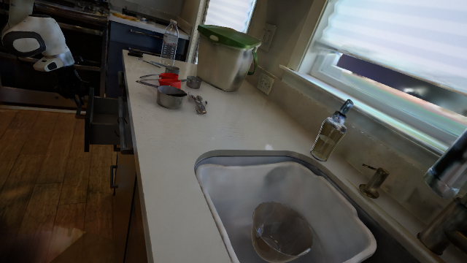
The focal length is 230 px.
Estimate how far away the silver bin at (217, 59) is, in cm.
101.5
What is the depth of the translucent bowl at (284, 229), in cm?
62.8
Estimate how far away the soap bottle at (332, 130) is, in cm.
65.9
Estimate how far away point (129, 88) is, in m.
0.735
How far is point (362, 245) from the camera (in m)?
0.515
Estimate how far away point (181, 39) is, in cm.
225.2
